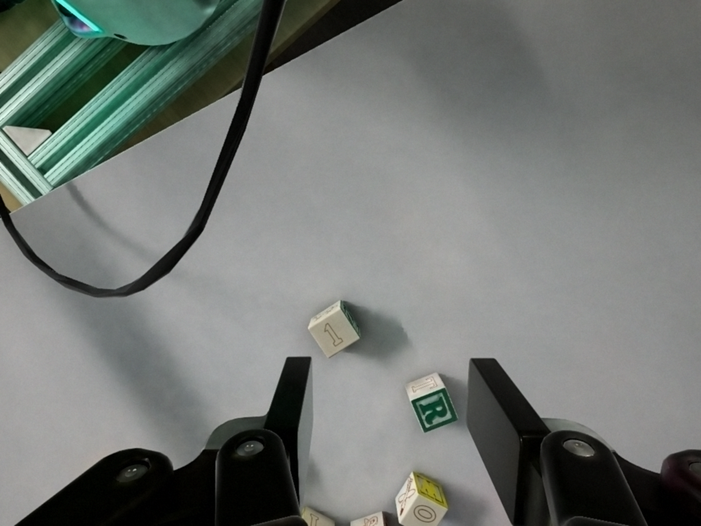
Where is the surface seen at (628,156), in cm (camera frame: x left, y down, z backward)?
(-22.5, -8.6, -34.0)

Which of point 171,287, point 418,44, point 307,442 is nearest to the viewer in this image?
point 307,442

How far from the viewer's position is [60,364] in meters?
0.356

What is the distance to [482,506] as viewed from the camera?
1.234 ft

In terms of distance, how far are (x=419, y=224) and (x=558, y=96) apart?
0.487 ft

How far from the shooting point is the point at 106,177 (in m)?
0.337

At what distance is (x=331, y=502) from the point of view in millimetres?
374

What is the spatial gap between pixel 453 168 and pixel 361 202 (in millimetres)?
79

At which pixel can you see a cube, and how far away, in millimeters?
(330,326), 323 millimeters

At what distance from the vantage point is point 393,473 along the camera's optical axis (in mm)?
371

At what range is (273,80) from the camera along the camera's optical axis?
1.081 ft

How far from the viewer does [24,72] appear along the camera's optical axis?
1.357ft

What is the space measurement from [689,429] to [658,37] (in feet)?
1.083

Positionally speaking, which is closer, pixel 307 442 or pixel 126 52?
pixel 307 442

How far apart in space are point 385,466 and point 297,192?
0.250 m

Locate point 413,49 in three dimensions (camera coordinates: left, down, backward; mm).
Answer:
(-49, -167, -328)

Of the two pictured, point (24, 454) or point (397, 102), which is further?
point (24, 454)

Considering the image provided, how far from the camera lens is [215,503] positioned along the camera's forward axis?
63 mm
